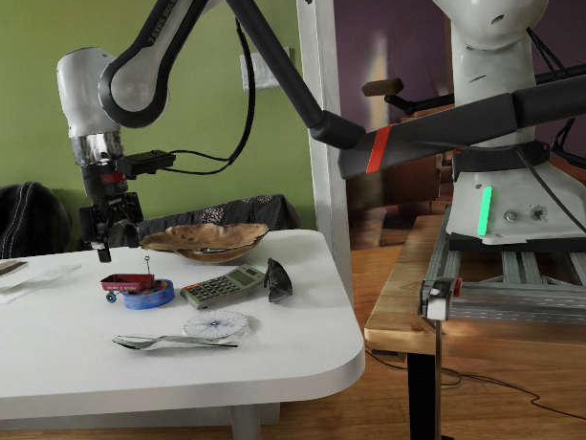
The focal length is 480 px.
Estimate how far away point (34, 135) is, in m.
1.868
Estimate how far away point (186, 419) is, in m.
1.726
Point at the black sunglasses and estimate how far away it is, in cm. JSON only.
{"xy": [279, 276], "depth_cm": 86.9}
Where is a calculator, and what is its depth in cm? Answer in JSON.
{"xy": [229, 281], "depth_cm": 88.1}
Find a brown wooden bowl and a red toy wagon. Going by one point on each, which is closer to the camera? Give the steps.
Brown wooden bowl: at (185, 238), depth: about 119.8 cm
Red toy wagon: at (112, 286), depth: about 88.3 cm
Compare the depths: 88.3 < 119.8
Closer to the camera: red toy wagon
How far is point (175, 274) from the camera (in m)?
1.032
